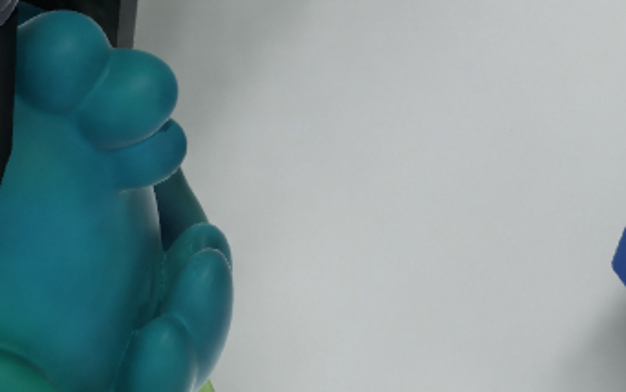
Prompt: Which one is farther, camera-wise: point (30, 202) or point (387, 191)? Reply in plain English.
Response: Measured from the camera, the farther of point (30, 202) and point (387, 191) is point (387, 191).

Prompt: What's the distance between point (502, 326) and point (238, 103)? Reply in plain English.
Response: The actual distance between point (502, 326) and point (238, 103) is close to 59 mm.

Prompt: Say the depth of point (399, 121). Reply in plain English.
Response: Along the camera's viewing axis, point (399, 121) is 586 mm out.

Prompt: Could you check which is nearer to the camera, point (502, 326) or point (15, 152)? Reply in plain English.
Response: Comparing how far point (502, 326) and point (15, 152) are from the camera, the nearer is point (15, 152).

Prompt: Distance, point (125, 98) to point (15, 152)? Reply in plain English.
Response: The segment joining point (125, 98) and point (15, 152) has a length of 15 mm.

